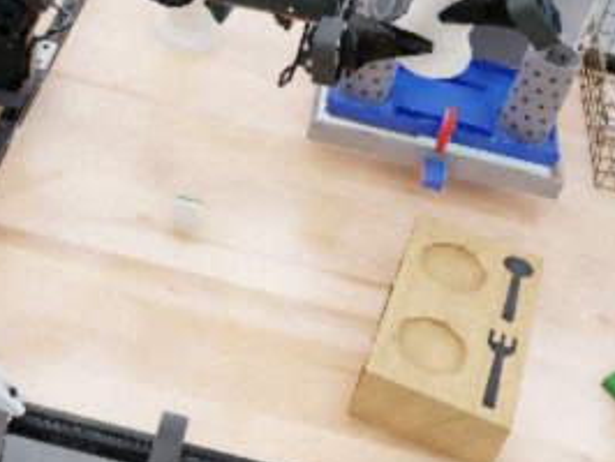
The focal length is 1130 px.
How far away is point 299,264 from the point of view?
111.2 centimetres

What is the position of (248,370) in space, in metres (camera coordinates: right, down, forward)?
(-0.052, 0.121, 1.007)

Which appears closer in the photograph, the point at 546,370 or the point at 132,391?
the point at 132,391

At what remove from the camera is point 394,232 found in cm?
117.7

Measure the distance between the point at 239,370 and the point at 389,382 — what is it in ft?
0.45

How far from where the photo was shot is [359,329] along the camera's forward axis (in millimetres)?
1071

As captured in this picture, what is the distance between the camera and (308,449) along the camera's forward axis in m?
0.96

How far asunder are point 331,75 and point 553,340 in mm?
358

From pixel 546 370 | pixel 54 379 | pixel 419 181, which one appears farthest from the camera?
pixel 419 181

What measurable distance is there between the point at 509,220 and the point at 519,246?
1.49 inches

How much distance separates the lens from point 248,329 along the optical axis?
1.04 m

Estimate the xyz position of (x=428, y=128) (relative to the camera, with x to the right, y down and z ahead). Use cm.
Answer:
(13.0, -11.0, 120.5)

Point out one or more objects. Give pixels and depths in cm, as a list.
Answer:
- wooden block (440, 338): 100.8 cm

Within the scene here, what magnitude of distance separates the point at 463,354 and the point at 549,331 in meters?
0.16

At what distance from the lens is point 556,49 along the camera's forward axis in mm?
1206

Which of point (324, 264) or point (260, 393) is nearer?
point (260, 393)

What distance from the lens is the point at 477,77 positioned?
1.31m

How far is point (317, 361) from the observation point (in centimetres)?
103.2
